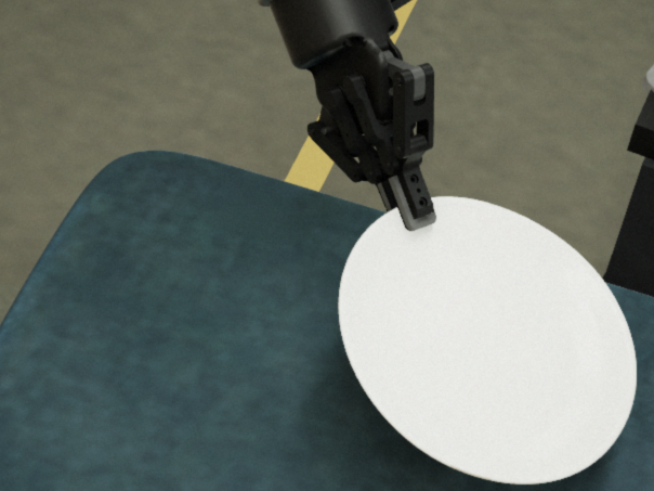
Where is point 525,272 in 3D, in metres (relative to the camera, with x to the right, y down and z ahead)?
(0.132, 0.018, 1.440)

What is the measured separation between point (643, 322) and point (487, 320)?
0.19 meters

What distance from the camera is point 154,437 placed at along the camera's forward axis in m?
1.42

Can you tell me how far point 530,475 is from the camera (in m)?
1.34

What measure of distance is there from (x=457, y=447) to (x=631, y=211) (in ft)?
1.41

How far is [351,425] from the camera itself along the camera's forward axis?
4.771 feet

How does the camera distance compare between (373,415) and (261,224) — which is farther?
(261,224)

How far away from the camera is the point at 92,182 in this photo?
158.0 centimetres

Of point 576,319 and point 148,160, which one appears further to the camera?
point 148,160

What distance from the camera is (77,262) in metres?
1.52

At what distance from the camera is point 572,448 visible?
1370 mm

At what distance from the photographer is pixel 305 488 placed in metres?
1.41

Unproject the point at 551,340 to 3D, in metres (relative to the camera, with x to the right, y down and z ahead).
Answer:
(0.147, 0.062, 1.421)

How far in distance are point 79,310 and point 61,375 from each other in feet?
0.20

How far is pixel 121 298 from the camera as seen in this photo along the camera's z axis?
1505mm

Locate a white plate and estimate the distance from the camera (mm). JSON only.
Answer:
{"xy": [523, 371], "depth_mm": 1399}

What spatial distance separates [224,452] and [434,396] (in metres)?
0.15

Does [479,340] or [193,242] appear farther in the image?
[193,242]
